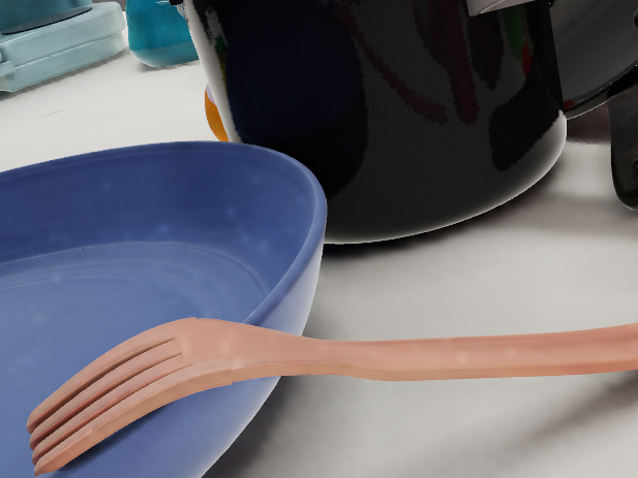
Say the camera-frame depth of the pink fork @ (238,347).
0.158 m.
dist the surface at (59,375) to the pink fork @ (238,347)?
0.104 m.
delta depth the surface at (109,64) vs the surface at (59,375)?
0.602 m.
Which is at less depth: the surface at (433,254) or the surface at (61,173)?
The surface at (433,254).
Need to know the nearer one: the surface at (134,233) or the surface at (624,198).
The surface at (624,198).
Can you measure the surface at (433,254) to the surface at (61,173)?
0.140 m.
